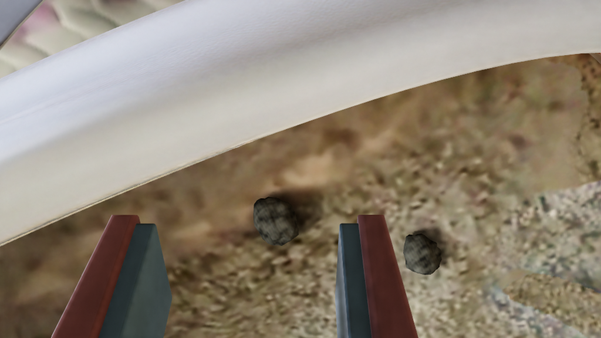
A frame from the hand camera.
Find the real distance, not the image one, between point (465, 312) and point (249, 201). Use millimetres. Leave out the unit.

131

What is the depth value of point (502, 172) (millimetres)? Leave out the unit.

280

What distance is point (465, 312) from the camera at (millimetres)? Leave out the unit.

298

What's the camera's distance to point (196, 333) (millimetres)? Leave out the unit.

293

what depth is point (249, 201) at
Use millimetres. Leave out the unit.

273

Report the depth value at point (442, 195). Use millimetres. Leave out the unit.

281

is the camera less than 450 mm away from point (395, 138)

yep

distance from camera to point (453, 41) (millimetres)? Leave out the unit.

139

